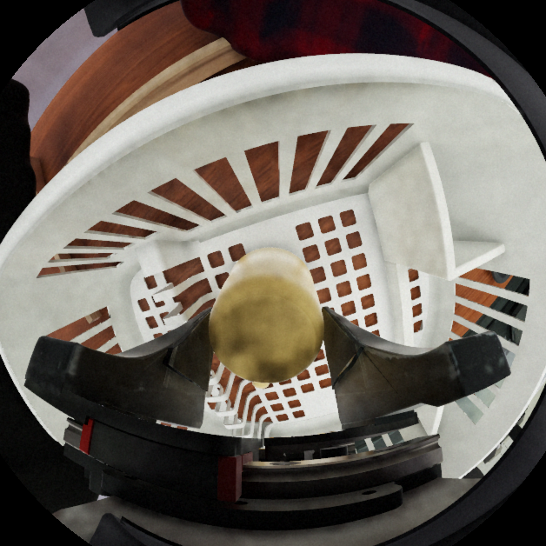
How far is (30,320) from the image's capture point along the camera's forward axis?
9.4 centimetres

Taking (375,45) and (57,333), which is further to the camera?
(57,333)

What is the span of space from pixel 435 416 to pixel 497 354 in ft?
0.610

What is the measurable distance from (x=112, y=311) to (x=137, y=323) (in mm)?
38

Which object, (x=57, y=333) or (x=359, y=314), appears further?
(x=57, y=333)

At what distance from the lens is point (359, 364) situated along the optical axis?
0.083m

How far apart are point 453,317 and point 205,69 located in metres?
0.362

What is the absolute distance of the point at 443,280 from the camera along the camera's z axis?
19.4cm

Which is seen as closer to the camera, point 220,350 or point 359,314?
point 220,350

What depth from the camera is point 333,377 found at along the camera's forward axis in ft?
0.384

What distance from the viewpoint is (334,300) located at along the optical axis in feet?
0.718

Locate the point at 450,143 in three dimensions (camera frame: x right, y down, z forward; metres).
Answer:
(0.107, -0.078, 0.090)

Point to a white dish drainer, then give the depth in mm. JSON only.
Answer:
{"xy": [476, 173], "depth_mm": 99}

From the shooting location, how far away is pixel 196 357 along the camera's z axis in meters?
0.106

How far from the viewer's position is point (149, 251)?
15.5cm

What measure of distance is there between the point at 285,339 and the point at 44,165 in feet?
1.364

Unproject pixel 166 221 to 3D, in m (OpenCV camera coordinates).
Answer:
(-0.109, -0.053, 0.208)

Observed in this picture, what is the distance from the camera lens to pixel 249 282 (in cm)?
11.5
